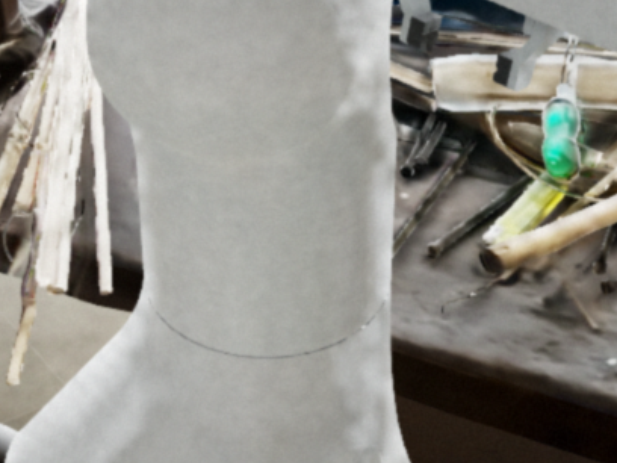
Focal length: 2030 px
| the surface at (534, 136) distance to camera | 1215 millimeters |
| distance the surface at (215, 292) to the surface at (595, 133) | 443 millimeters |
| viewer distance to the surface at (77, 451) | 901 millimeters |
